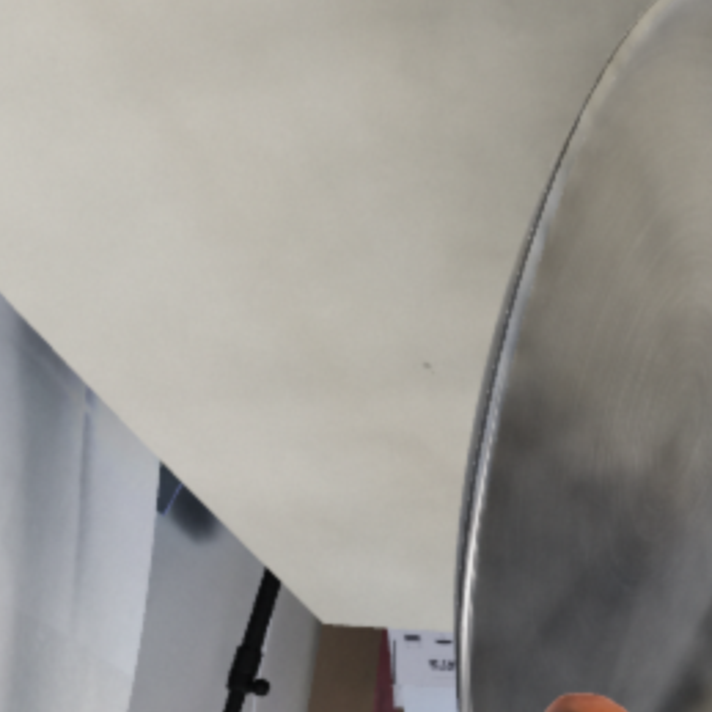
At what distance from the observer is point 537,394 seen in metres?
0.19

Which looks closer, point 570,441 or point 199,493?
point 570,441

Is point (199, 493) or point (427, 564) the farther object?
point (427, 564)

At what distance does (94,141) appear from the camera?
391 mm

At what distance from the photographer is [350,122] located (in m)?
0.36

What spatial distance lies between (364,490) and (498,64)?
1.272 feet

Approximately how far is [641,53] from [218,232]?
273mm

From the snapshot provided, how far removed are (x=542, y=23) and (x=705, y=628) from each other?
0.23 m

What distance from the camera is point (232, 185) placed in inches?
15.90

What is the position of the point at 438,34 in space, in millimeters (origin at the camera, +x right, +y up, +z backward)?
(29, 119, -317)

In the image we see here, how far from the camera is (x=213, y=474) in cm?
66.7

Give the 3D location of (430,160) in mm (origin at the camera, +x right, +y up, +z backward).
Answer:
(30, 82, -372)

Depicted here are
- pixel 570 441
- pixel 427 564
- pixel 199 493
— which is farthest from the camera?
pixel 427 564

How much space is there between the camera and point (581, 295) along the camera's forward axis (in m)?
0.19

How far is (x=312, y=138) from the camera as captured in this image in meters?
0.37

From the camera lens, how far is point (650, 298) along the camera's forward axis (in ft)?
0.73

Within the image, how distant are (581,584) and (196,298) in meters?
0.31

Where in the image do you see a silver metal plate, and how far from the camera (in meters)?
[702, 166], 0.235 meters
